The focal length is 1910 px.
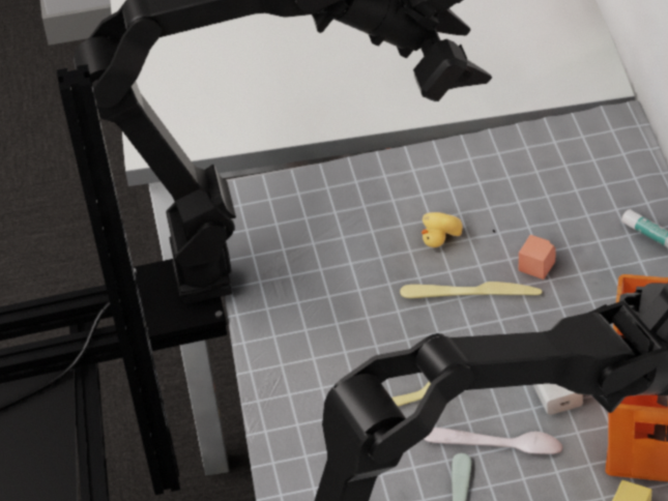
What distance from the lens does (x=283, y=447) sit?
222.7 cm

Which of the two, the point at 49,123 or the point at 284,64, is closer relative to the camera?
the point at 284,64

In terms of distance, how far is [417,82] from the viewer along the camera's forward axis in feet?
7.028

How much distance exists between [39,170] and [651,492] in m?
1.820

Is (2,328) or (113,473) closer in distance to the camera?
(2,328)

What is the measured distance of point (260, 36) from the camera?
9.031 feet

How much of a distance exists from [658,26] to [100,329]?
0.805m

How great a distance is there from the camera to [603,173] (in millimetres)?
2504

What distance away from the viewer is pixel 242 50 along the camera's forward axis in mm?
2735

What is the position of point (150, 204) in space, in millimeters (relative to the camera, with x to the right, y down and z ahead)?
(-344, -86, 3572)

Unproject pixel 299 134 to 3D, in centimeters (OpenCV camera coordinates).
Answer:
(-4.7, -15.9, 260.3)

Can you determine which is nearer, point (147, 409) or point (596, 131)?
point (147, 409)

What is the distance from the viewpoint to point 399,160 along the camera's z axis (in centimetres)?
254.7

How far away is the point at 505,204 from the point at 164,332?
1.567 feet

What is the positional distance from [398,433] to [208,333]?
0.715 meters

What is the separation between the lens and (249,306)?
2.385m

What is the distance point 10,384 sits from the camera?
7.738ft
